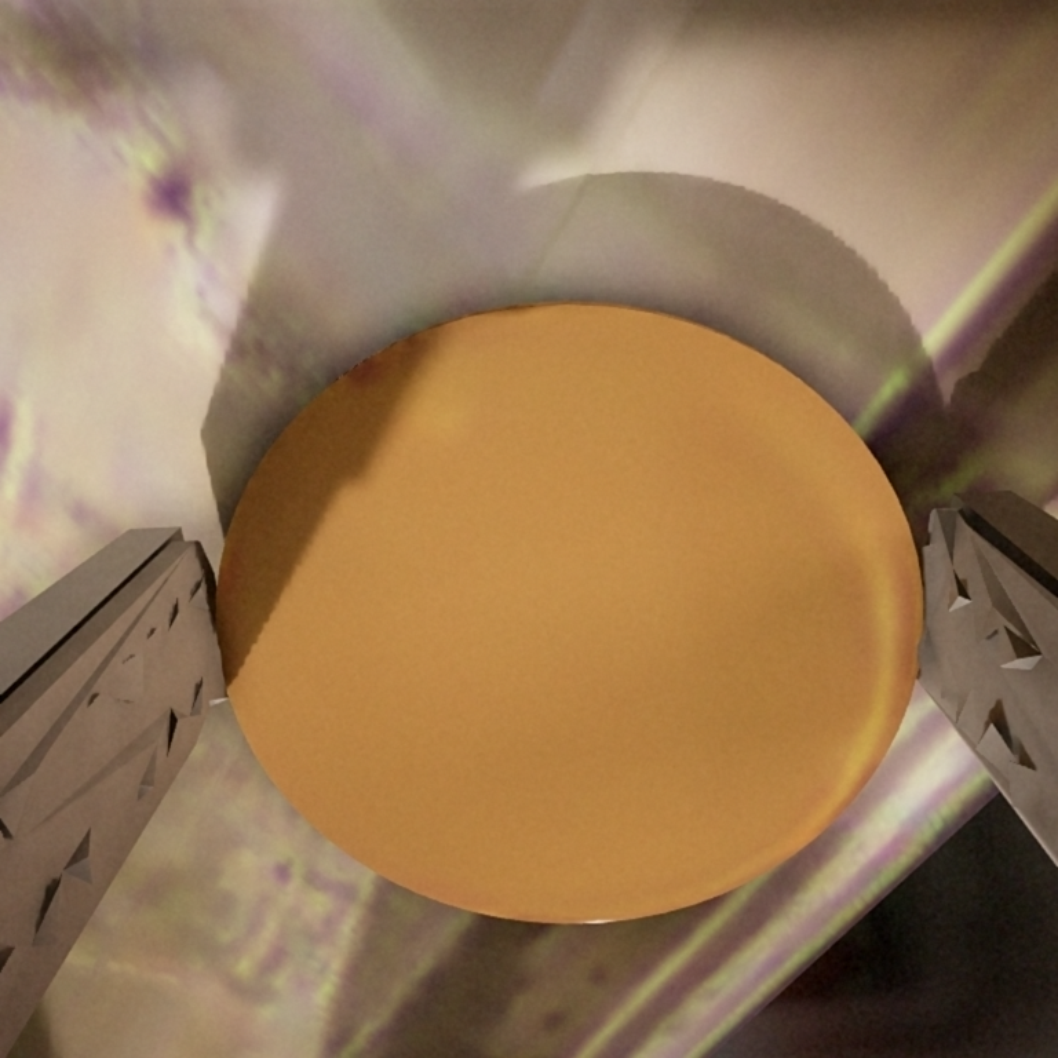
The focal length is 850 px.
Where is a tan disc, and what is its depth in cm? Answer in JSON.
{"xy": [489, 681], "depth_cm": 7.1}
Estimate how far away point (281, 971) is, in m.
0.102
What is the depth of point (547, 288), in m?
0.070
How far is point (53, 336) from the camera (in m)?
0.073
